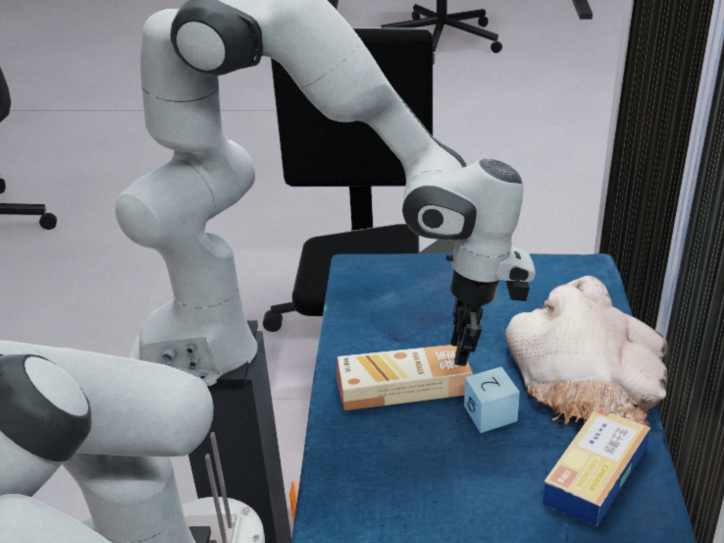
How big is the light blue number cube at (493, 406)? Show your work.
Real size ≈ 9.7 cm
Edges: (483, 372), (500, 427)
Size in the image = sqrt((500 - 483)^2 + (427 - 372)^2) = 58 px
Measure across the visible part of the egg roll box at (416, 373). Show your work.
Real size ≈ 22.9 cm
Edges: (337, 384), (469, 367)
Size in the image = sqrt((469 - 337)^2 + (384 - 367)^2) = 133 px
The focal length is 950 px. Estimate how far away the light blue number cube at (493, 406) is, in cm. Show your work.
Depth = focal length * real size / size in the image = 950 * 9.7 / 58 = 158.9 cm
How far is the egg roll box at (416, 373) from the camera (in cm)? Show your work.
Depth = focal length * real size / size in the image = 950 * 22.9 / 133 = 163.6 cm
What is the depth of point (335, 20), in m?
1.29
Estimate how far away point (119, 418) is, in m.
1.04
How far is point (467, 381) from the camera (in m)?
1.59
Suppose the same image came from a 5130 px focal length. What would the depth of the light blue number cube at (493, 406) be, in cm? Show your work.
Depth = focal length * real size / size in the image = 5130 * 9.7 / 58 = 857.9 cm
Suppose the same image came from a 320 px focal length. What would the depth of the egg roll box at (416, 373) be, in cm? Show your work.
Depth = focal length * real size / size in the image = 320 * 22.9 / 133 = 55.1 cm
